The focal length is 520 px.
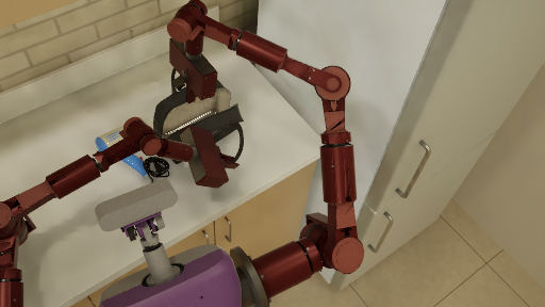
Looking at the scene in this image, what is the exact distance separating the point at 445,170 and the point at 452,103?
542mm

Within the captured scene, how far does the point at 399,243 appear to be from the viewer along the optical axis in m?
2.328

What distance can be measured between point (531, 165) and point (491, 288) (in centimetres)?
62.0

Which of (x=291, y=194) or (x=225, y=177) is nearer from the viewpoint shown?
(x=225, y=177)

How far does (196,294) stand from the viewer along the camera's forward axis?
1026mm

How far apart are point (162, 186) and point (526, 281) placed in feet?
6.619

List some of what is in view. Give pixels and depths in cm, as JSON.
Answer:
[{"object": "black coiled cord", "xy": [147, 164], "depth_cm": 151.8}]

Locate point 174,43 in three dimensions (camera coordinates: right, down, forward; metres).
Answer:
(-0.252, -0.282, 1.343)

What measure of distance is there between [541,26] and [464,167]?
77.6 centimetres

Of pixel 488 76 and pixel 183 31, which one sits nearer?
pixel 183 31

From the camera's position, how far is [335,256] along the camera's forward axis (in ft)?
3.724

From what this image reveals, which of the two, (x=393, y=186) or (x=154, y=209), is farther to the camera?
(x=393, y=186)

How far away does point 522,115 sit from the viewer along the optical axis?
2.038 meters

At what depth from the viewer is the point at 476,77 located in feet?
4.361

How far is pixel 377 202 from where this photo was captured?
164.4 cm

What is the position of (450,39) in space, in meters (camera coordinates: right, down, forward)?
(0.373, -0.237, 1.096)

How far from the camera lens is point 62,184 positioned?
1159 millimetres

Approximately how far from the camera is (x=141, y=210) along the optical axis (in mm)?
1011
